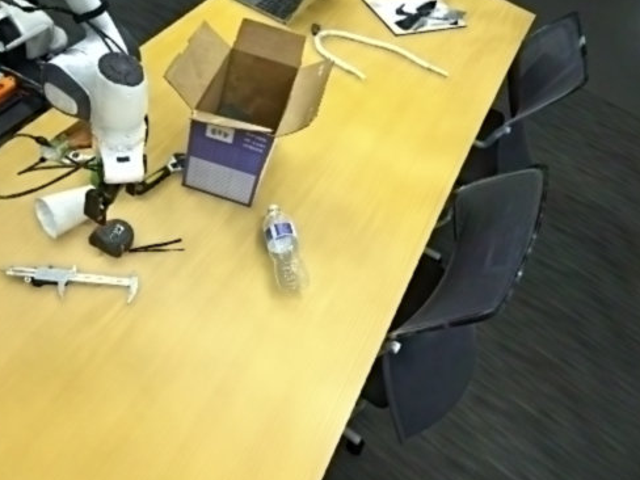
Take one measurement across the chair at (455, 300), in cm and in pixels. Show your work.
True size ≈ 65.9 cm
Opposite edges: (396, 430), (515, 169)
Size in pixels = √((515 - 396)² + (430 - 169)²) = 287 px
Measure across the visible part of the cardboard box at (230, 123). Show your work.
True size ≈ 39.9 cm
Opposite edges: (209, 193), (263, 22)
Size in pixels = √((263 - 209)² + (193 - 22)²) = 179 px
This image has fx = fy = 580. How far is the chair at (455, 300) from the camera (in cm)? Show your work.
Distance = focal length × true size / size in pixels = 580 × 65.9 / 287 = 133.2 cm
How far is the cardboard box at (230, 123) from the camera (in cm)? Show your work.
Distance = focal length × true size / size in pixels = 580 × 39.9 / 179 = 129.3 cm
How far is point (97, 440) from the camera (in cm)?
92.9
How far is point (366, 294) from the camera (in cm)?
122.6
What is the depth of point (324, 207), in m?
1.37
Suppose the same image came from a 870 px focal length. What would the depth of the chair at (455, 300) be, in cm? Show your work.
Distance = focal length × true size / size in pixels = 870 × 65.9 / 287 = 199.8 cm
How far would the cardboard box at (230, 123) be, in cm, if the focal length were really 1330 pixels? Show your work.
Distance = focal length × true size / size in pixels = 1330 × 39.9 / 179 = 296.5 cm
